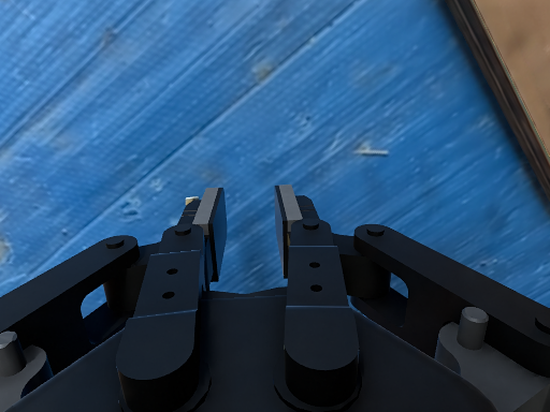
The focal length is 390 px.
how far from pixel (522, 21) are the gripper tips right now
I need it in cm. My estimate: 13.5 centimeters.
what's the forward distance to pixel (489, 11) from the fingertips along the gripper's axis
I need it in cm. Approx. 2.6 centimeters.
fingers to pixel (504, 10) how far
I need it in cm. 13.0 centimeters in a straight line.
Is the arm lined up on pixel (489, 11), give or take 5 centimeters? Write 1 for yes and 0 for no. 0
